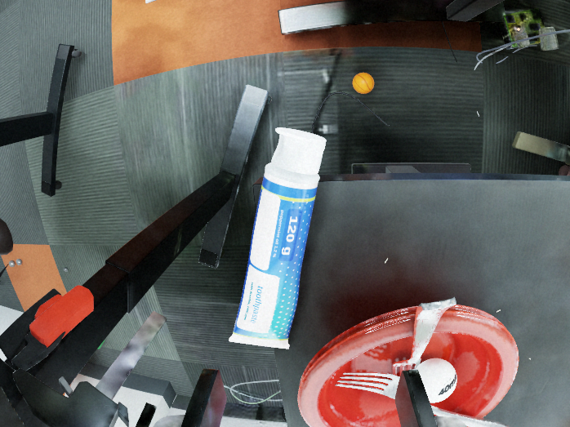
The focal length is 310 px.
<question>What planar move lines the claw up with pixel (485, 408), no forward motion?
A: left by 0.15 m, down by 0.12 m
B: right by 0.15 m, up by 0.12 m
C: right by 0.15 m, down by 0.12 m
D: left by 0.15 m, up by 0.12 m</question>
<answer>C</answer>
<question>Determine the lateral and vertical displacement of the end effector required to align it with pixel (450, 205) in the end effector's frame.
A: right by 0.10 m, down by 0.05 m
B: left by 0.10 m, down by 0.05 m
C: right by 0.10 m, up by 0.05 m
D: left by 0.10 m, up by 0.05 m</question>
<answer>C</answer>
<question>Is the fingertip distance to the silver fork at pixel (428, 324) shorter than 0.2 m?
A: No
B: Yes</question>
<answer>B</answer>
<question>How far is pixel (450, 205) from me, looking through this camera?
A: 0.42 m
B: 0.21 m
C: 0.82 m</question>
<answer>B</answer>
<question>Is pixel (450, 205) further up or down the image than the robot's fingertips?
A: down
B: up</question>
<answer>B</answer>
